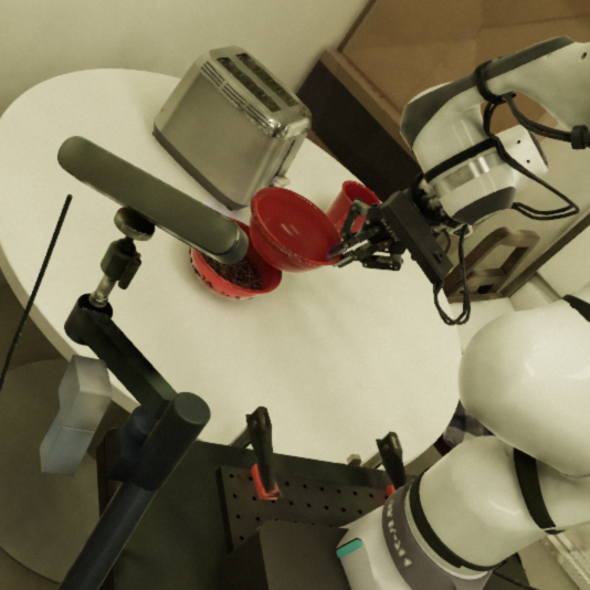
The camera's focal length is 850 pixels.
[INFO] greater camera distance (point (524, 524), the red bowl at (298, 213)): the red bowl at (298, 213)
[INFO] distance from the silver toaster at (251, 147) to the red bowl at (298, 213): 0.5 ft
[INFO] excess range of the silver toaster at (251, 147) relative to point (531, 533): 2.2 ft
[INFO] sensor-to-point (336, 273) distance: 5.1 ft
